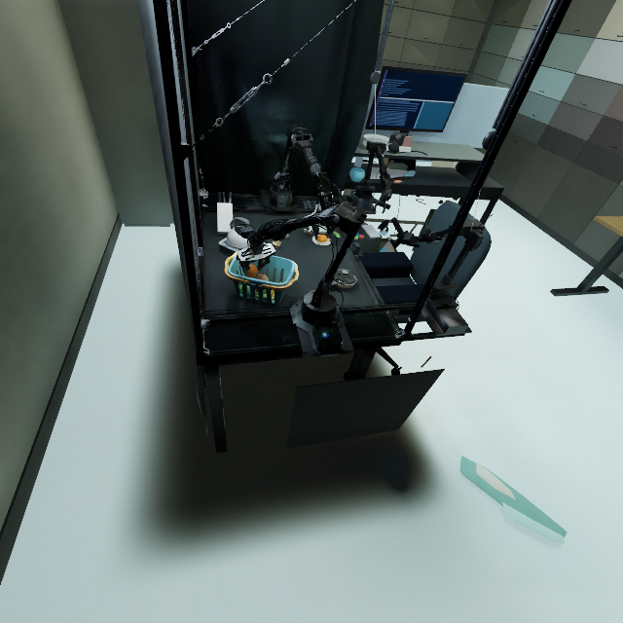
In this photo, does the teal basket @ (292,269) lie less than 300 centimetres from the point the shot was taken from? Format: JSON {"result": true}
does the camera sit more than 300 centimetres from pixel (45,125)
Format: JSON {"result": false}
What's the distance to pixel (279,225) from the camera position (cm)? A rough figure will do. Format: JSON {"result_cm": 107}
